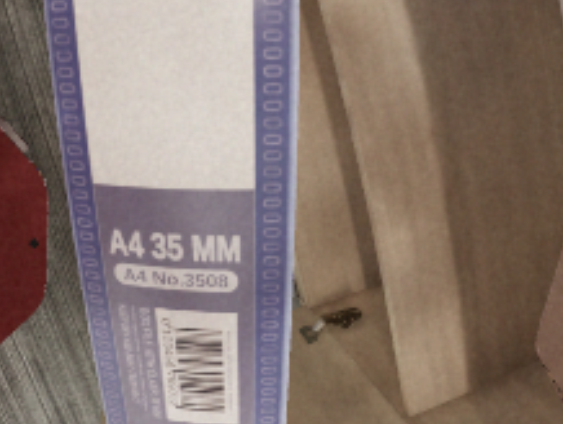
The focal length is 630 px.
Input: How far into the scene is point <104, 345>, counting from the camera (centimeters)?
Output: Approximately 11.2 centimeters.
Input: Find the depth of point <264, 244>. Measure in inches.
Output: Approximately 3.9 inches.
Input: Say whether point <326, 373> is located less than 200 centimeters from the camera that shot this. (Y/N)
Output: Y.
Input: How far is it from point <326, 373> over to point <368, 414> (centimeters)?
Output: Approximately 14.0 centimeters.
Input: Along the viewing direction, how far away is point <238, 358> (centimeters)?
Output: Approximately 10.9 centimeters.
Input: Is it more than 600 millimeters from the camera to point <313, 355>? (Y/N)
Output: Y.
